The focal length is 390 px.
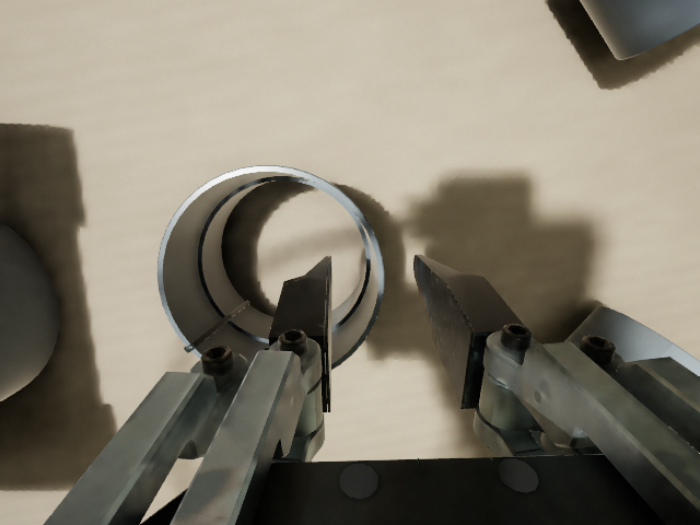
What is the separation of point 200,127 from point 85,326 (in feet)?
0.38

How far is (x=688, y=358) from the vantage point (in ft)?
0.47

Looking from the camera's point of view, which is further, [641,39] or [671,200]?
[671,200]

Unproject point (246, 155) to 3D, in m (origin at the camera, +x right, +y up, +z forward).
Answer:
(-0.049, 0.050, 0.181)

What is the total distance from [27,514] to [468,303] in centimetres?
27.3

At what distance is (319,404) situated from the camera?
74 mm

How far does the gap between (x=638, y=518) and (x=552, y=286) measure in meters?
0.17

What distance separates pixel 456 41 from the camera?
17.4 centimetres

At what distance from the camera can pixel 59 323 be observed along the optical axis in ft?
0.64

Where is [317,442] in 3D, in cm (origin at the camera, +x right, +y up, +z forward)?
(-0.6, -3.6, 7.6)

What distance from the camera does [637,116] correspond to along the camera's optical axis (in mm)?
183

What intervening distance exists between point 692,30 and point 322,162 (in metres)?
0.18

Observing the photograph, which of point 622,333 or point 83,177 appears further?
point 83,177

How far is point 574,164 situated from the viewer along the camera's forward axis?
186mm

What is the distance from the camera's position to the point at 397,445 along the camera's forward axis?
0.693 feet

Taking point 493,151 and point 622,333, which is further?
point 493,151

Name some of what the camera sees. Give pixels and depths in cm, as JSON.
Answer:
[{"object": "pipe socket", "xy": [206, 312], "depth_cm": 15.2}]

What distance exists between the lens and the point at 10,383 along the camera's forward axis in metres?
0.17
